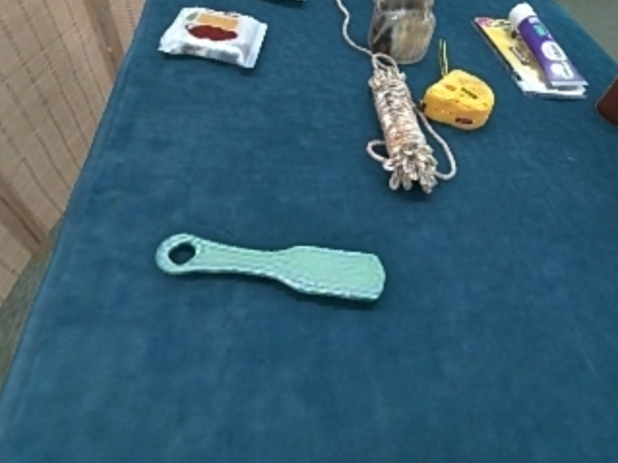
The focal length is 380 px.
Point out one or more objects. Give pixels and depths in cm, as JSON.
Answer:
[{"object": "green utensil", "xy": [363, 283], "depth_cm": 27.1}, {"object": "jar", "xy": [409, 0], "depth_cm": 40.2}, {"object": "yellow tape measure", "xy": [463, 90], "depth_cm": 38.7}]

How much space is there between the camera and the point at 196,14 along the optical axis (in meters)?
0.430

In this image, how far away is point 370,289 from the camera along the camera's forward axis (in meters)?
0.269

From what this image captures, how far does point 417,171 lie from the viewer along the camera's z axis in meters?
0.325

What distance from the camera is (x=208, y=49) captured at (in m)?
0.405

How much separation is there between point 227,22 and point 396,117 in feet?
0.762

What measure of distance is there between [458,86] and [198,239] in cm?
31.0

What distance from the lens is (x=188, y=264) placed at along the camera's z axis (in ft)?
0.904

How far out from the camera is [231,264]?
276 millimetres

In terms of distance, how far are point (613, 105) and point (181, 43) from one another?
0.519 metres

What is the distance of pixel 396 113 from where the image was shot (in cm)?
35.1

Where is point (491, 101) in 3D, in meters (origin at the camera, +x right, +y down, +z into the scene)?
(0.200, -0.143, 0.383)

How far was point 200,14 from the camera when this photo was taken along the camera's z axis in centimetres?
43.1

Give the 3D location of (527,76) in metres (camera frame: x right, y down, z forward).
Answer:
(0.299, -0.212, 0.466)
